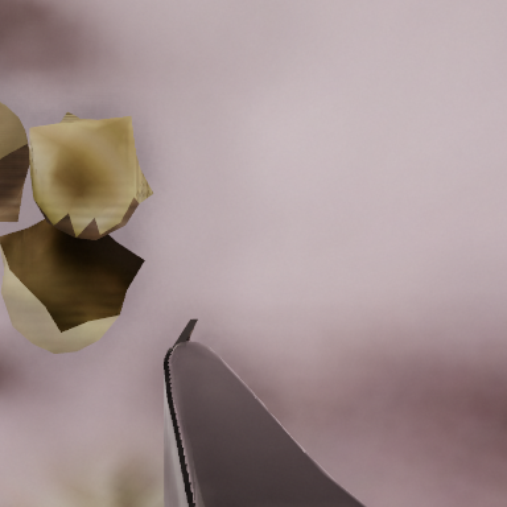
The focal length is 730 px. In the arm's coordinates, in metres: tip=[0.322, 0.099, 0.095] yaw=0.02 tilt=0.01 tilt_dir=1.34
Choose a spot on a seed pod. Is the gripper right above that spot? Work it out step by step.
Seed pod: pixel (45, 266)
Going straight down, the gripper lands at: (66, 310)
Offset right in the image ~ 0.000 m
Offset up in the image ~ 0.012 m
Image right, in the arm's axes = (cos(yaw), sin(yaw)) = (cos(0.02), sin(0.02)) = (1.000, 0.020)
Image up, in the arm's axes = (-sin(yaw), cos(yaw)) = (-0.020, 1.000)
Move = offset right * image right + offset up * image up = 0.000 * (1.000, 0.020) + 0.012 * (-0.020, 1.000) = (0.000, 0.012) m
Target = tip + move = (0.322, 0.099) + (0.000, 0.012) = (0.322, 0.111) m
Length of the move = sqrt(0.000**2 + 0.012**2) = 0.012 m
Lined up (within 0.02 m)? 0.012 < 0.02, so yes
